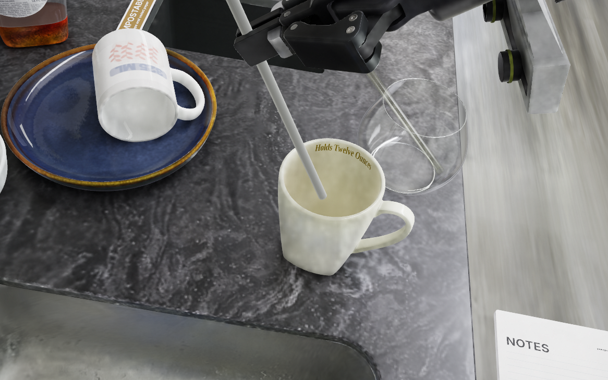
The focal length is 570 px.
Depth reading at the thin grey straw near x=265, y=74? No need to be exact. Around 41 centimeters.
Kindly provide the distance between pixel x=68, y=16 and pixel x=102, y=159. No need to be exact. Around 28 centimeters.
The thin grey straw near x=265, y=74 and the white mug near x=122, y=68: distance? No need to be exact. Around 24 centimeters.
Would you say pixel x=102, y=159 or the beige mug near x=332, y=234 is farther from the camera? Pixel x=102, y=159.
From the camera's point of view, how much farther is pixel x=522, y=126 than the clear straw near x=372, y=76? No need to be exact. Around 148 centimeters.
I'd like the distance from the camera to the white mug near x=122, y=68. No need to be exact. Around 58 centimeters.
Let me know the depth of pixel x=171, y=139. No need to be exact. Around 64 centimeters.
